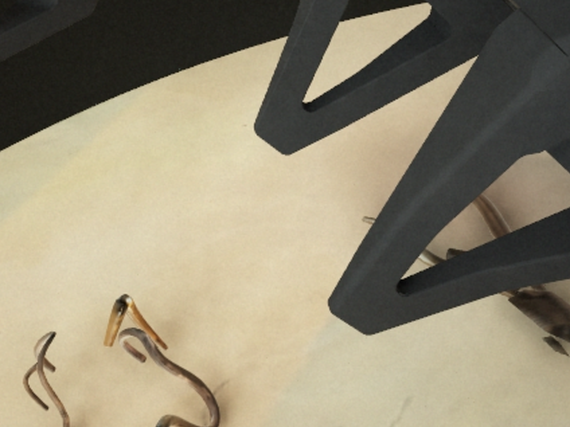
### What's the distance between the spot at <225, 38> and the spot at <218, 26>?
A. 0.2 feet
B. 0.4 feet
C. 0.9 feet
D. 1.8 feet
A. 0.2 feet

### Please estimate how far the spot at <456, 198> lies from the spot at <135, 61>.
A. 3.8 feet
B. 6.2 feet
B. 6.2 feet

### Give me the direct distance from the spot at <43, 70> to the spot at <432, 47>.
A. 6.1 feet
B. 11.1 feet
A. 6.1 feet

### Find the depth of the spot at <218, 26>.
A. 3.3 feet
B. 7.0 feet
B. 7.0 feet

### Depth check: which is nearer the camera, the spot at <432, 47> or the spot at <43, 70>?
A. the spot at <432, 47>
B. the spot at <43, 70>
A. the spot at <432, 47>

### Where along the depth axis is the spot at <135, 61>, counting from the camera?
A. 3.8 feet
B. 6.7 feet
B. 6.7 feet

### What depth does the camera see the spot at <225, 38> at?
A. 14.6 feet
B. 3.2 feet
C. 6.8 feet
C. 6.8 feet

### Say the depth of the spot at <535, 51>. Use feet.
0.6 feet.

